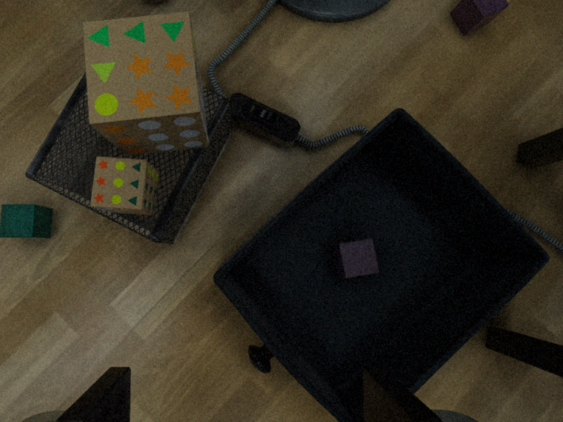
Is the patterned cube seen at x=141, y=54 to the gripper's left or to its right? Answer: left
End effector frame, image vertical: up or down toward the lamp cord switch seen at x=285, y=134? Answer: up
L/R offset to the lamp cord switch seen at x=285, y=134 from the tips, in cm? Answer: right by 3.5 cm
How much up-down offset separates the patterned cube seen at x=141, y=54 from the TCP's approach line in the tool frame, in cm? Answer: up by 15.3 cm
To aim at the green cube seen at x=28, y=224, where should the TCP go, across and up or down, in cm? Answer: left by 16.2 cm, then up by 7.0 cm
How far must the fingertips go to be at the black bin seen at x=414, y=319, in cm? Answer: approximately 17.2 cm
